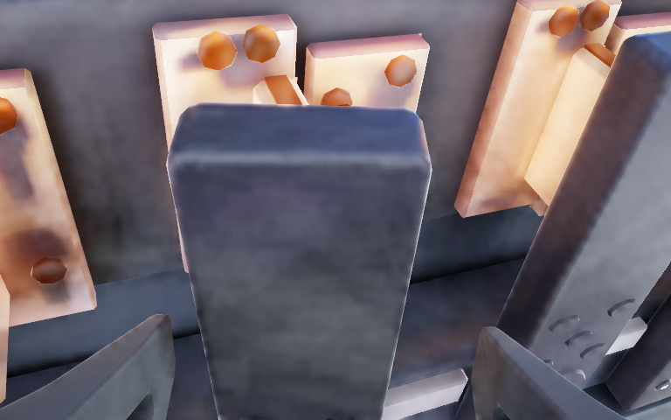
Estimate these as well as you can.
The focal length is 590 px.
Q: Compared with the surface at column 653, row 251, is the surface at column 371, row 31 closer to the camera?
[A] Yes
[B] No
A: [A]
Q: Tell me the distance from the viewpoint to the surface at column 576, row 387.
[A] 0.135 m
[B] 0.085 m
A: [B]
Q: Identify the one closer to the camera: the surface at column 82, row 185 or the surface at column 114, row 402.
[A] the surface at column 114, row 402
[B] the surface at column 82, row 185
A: [A]
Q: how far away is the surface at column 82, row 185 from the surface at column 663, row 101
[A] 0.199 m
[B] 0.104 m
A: [B]
